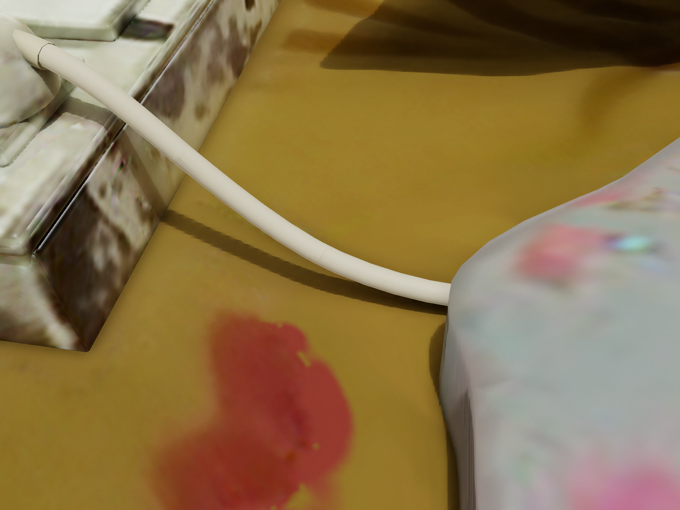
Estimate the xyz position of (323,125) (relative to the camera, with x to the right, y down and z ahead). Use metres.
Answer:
(-0.006, -0.049, 0.242)

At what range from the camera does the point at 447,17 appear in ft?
0.96

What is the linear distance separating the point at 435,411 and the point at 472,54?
0.17m

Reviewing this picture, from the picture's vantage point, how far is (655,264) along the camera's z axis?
0.397ft

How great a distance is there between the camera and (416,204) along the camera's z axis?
0.21 metres

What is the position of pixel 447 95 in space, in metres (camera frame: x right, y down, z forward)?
(0.041, -0.061, 0.247)

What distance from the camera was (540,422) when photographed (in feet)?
0.37

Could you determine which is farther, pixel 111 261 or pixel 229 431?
pixel 111 261

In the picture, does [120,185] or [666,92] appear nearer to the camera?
[120,185]

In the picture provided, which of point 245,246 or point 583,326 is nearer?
point 583,326

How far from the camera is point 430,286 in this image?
6.68 inches

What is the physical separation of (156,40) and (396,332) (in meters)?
0.12

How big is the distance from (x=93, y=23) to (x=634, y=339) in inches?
6.93

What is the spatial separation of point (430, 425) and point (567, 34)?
0.652 feet

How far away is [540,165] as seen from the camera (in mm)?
219

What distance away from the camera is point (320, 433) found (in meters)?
0.15

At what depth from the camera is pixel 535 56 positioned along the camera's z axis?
25.9 centimetres

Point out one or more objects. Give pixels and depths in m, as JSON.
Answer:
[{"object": "white power cord", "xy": [195, 168], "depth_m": 0.163}]
